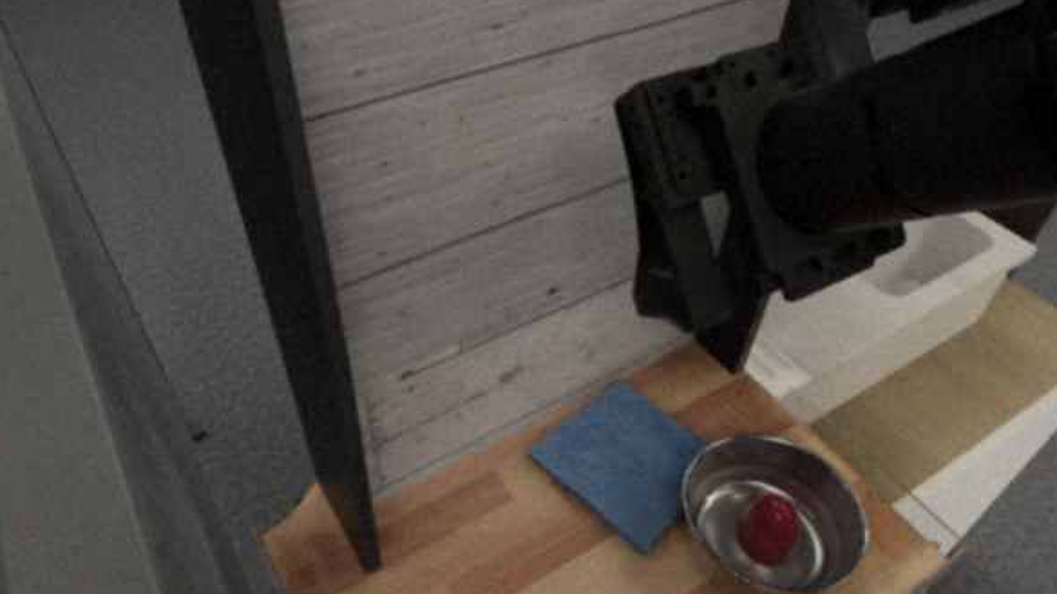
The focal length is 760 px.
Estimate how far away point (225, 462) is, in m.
1.248
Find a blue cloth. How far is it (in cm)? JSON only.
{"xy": [627, 480], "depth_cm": 54.5}
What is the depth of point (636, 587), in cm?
49.8
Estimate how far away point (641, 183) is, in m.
0.316
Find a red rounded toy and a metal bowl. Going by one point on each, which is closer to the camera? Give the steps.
Red rounded toy: pixel (771, 522), depth: about 49.0 cm
Metal bowl: pixel (790, 469), depth: about 54.1 cm
Depths: 49.0 < 54.1
Answer: red rounded toy
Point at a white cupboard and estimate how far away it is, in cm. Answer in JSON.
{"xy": [967, 489], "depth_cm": 81.2}
